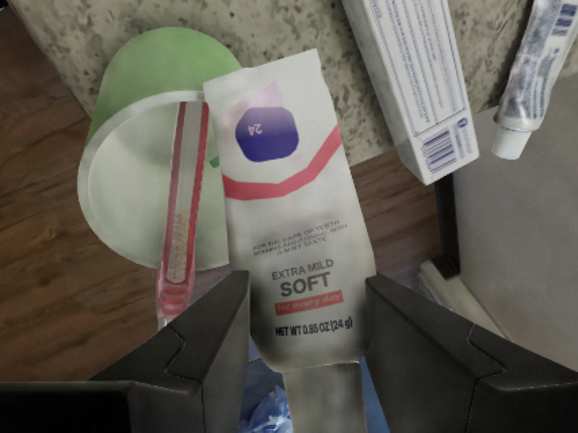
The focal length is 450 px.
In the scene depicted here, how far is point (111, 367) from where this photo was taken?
2.34 inches

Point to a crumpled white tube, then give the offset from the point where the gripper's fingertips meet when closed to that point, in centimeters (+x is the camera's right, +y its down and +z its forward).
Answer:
(532, 65), offset (13.1, -10.1, 14.2)

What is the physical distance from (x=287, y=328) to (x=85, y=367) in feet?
5.817

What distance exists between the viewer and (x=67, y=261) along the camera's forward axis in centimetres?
130.4

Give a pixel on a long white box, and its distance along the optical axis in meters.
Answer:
(406,60), 0.210 meters

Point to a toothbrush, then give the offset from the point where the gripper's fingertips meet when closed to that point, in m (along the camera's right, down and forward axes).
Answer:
(176, 290), offset (-0.044, 0.009, 0.052)

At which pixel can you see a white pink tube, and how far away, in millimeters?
[278, 118], 120 millimeters

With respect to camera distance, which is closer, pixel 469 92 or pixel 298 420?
pixel 298 420

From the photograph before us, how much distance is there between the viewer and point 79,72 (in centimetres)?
20.3

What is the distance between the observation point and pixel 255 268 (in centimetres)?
10.7

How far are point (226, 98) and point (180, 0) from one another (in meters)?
0.099

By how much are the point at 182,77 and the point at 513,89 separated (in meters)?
0.199

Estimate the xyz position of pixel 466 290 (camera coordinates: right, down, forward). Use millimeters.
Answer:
(626, 261, 1614)

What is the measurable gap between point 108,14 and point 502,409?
0.674 feet

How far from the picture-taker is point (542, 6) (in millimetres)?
237

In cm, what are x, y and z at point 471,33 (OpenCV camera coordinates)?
(9.7, -9.8, 24.4)

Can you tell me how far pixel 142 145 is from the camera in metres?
0.223

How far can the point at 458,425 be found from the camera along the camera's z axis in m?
0.064

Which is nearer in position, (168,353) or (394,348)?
(168,353)

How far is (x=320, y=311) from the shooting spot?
9.5 centimetres

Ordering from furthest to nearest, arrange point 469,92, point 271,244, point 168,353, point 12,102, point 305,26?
1. point 12,102
2. point 469,92
3. point 305,26
4. point 271,244
5. point 168,353
